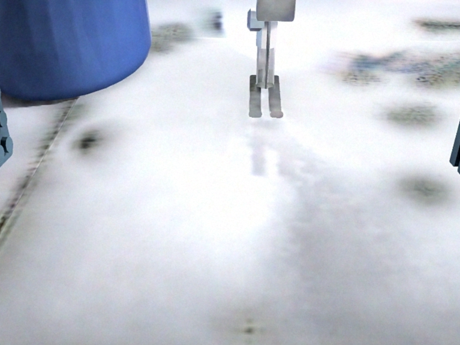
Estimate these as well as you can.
Tell me which is closer to the gripper: the spot at pixel [374, 141] or the spot at pixel [438, 114]. -> the spot at pixel [374, 141]
How far left or right of the fingertips is the spot at pixel [264, 11] (millimetres)? -> My estimate is 8 millimetres right.
how far ahead along the gripper direction is the spot at pixel [264, 11]
Report lengths in millimetres. -> 42 millimetres more.
In the tool frame, what's the up-or-down component of the offset to the spot at pixel [264, 11] from the tool axis (millimetres)? -> Go 8 millimetres up.
